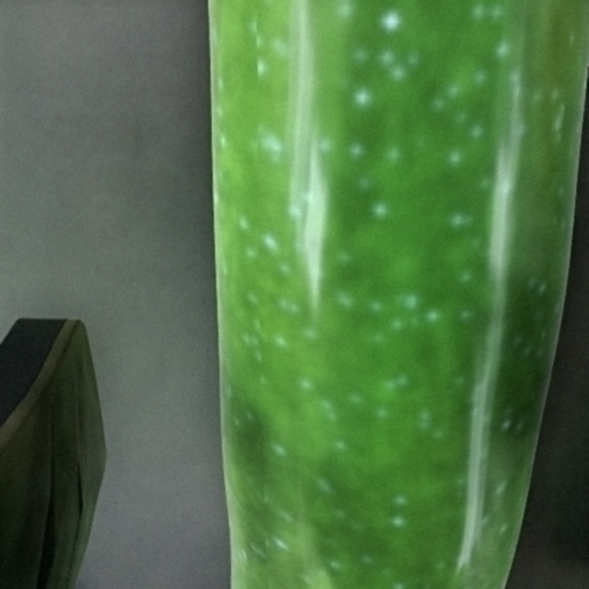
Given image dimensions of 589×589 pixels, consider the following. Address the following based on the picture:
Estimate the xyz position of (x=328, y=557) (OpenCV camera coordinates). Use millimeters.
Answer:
(4, 29, 74)

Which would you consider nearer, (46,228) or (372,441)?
(372,441)

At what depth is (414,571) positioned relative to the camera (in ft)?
0.238

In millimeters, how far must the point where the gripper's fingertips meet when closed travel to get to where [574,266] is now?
42

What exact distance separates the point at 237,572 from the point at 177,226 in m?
0.049

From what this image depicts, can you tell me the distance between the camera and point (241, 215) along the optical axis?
2.57 inches

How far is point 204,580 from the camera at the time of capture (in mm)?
133

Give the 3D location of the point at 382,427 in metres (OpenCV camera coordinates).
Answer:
(0.009, 0.013, 0.066)

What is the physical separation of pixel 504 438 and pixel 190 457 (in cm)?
6.5

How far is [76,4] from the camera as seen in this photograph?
0.086 m

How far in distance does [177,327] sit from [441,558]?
54mm

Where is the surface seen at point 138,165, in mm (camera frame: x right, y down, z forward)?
(-22, -18, 95)

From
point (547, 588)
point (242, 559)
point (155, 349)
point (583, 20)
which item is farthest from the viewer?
point (547, 588)

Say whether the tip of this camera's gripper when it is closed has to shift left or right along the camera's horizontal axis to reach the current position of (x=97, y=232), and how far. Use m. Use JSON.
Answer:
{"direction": "left", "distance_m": 0.038}

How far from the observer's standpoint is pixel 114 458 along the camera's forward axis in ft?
0.391

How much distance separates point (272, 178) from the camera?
0.199 feet

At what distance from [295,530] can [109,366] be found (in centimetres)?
4.9

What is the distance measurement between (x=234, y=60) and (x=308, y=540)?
0.051 meters

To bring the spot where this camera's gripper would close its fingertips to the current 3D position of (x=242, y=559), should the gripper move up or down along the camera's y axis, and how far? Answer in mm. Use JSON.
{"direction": "down", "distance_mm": 25}

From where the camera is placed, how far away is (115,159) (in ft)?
0.312

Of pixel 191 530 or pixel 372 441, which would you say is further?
pixel 191 530

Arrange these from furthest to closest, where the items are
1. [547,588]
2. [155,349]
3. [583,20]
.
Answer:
[547,588], [155,349], [583,20]

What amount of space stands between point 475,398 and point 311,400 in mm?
16

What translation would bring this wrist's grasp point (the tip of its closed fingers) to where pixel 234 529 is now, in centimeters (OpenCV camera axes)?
(-1.6, 2.1, 0.5)

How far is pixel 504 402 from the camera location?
6.8cm

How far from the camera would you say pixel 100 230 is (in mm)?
100

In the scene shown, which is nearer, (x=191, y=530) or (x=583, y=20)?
(x=583, y=20)
